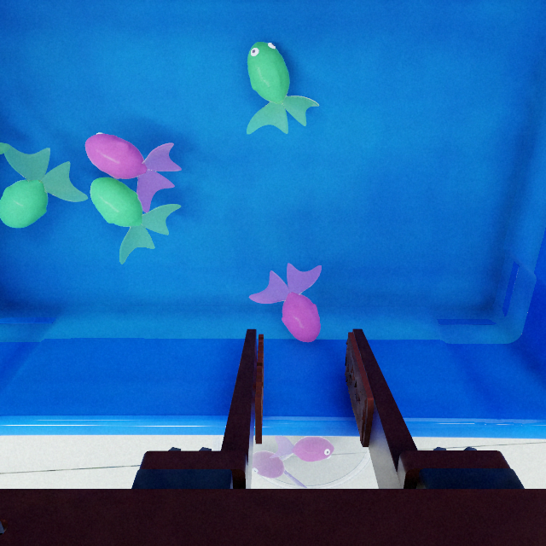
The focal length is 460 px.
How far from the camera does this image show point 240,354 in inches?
8.61

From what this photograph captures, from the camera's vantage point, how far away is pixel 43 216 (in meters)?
0.236

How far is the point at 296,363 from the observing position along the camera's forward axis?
0.699ft

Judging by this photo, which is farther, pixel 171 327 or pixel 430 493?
pixel 171 327

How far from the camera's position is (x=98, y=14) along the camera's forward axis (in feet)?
0.655

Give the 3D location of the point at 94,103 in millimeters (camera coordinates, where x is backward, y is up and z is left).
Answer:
(-214, 79, 83)

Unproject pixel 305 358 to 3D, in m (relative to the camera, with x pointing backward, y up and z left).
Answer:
(-0.217, -0.040, -0.015)

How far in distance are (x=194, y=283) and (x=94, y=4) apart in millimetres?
137

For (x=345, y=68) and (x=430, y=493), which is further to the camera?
(x=345, y=68)

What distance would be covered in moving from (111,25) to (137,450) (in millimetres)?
247

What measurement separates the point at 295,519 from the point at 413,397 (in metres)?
0.112

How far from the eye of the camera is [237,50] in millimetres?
205

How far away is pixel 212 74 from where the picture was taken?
0.209 m

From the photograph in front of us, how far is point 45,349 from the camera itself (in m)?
0.222

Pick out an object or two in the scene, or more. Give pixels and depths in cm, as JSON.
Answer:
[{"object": "pink toy fish", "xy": [303, 316], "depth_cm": 22.0}, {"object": "green toy fish", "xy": [28, 204], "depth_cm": 19.9}]

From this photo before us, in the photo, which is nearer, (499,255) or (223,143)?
(223,143)

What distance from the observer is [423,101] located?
0.214 meters
